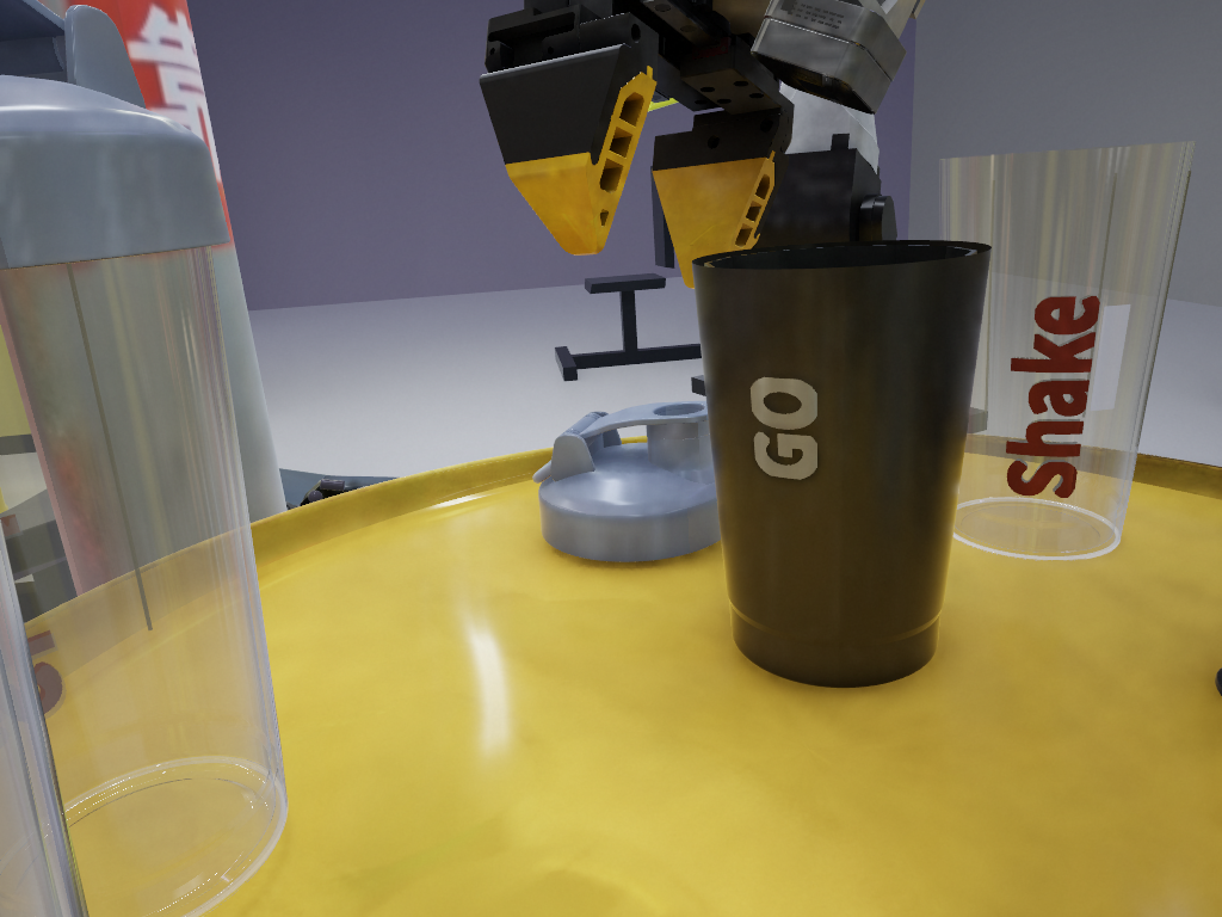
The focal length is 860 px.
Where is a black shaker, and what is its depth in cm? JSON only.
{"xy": [862, 565], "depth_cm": 25.5}
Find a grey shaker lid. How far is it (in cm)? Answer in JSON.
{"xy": [628, 494], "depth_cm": 37.8}
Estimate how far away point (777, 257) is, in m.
0.301
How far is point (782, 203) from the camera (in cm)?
52.8
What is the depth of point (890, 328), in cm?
22.9
